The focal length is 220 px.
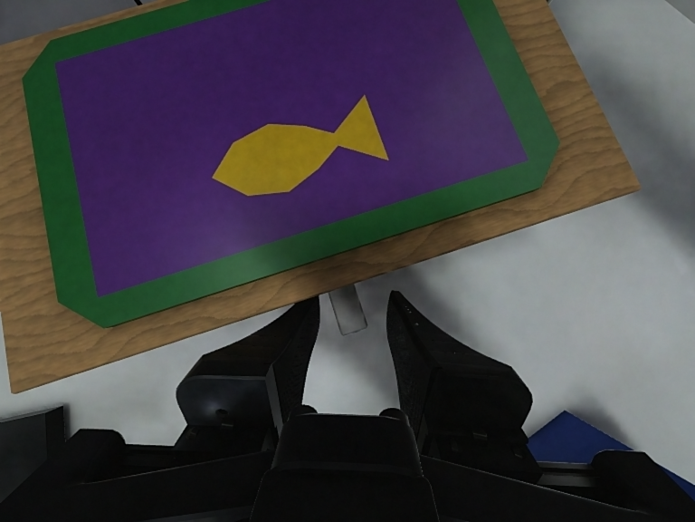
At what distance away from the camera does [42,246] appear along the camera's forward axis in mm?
89

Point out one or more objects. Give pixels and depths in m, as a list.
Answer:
- purple green panel (311, 101): 0.090 m

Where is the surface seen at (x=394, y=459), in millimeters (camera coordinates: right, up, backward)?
(6, -25, -27)

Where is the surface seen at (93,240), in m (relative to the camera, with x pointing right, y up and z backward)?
(-0.099, 0.008, -0.084)

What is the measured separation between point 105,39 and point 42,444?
0.897ft

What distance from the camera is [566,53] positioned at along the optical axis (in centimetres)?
9.6

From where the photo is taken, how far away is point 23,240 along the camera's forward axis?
8.9cm

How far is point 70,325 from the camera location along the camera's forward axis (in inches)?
3.34

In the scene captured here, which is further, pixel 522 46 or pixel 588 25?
pixel 588 25

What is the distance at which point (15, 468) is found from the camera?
0.525 ft

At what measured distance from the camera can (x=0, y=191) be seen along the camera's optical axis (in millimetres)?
92

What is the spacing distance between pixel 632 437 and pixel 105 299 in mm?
349

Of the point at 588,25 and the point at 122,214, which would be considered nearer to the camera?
the point at 122,214

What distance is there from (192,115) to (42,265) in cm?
8.6

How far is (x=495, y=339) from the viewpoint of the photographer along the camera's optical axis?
0.179 m

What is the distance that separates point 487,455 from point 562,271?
0.203 meters

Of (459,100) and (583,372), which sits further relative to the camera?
(583,372)

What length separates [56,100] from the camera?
0.092 m
